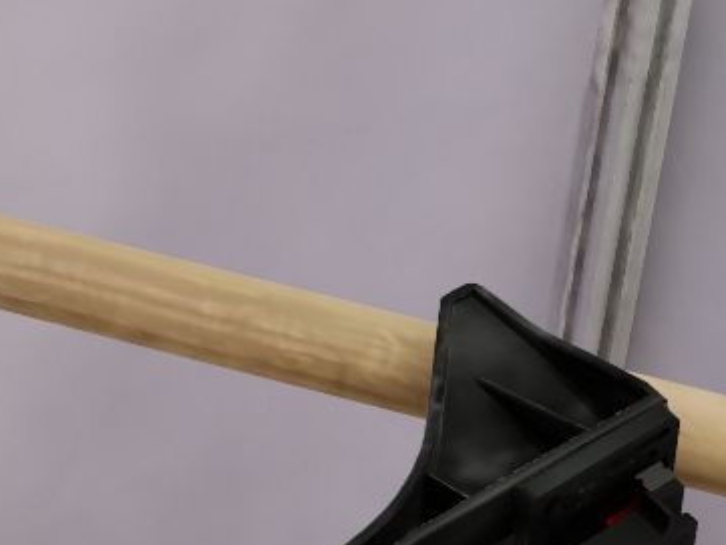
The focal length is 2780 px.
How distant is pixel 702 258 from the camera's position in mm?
1334

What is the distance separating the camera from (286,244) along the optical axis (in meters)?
1.28

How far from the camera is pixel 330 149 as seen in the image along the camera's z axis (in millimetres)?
1265

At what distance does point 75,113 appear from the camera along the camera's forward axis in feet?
3.86

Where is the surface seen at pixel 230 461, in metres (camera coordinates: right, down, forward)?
(-0.063, 0.090, 1.329)

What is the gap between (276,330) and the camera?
813mm

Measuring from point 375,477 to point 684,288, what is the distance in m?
0.18

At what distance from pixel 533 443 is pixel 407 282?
59.5 cm

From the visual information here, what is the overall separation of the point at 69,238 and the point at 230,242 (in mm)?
426

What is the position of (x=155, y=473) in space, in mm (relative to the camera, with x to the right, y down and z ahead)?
(-97, 95, 1306)

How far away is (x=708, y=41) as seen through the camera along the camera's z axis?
1.30 m

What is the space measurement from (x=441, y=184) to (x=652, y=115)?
10.6cm

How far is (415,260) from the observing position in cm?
132.8

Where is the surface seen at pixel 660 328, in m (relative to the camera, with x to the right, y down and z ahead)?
(0.146, 0.028, 1.374)

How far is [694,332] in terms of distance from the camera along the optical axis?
135.1cm

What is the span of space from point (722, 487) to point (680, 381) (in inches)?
22.84

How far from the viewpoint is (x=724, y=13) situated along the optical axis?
128.4 cm

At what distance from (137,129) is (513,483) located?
0.53m
